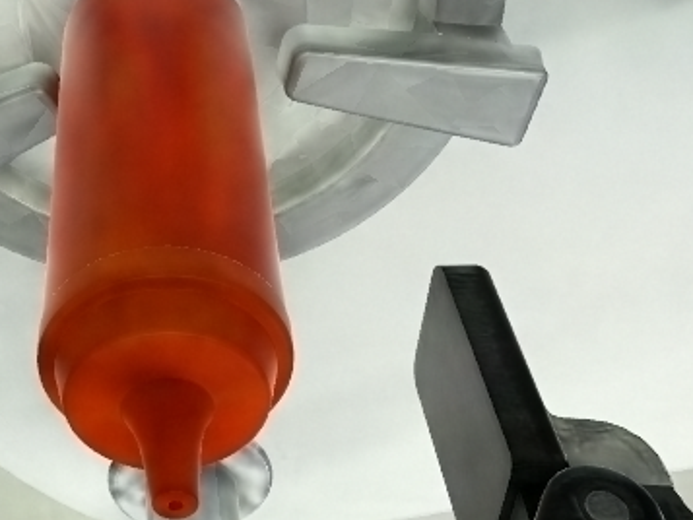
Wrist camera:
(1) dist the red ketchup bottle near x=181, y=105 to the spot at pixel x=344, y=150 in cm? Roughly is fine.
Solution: 8
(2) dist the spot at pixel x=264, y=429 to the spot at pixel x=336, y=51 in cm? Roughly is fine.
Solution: 13
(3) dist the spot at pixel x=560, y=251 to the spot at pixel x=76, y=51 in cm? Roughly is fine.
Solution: 14
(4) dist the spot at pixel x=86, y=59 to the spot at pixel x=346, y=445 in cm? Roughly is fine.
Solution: 16
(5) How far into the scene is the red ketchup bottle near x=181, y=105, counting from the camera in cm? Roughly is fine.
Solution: 17
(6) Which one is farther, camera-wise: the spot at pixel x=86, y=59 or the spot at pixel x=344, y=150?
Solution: spot at pixel x=344, y=150
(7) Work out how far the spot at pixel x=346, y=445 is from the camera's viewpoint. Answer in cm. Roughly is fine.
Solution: 32
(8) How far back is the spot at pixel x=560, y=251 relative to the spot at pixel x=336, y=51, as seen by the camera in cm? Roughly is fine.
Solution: 7
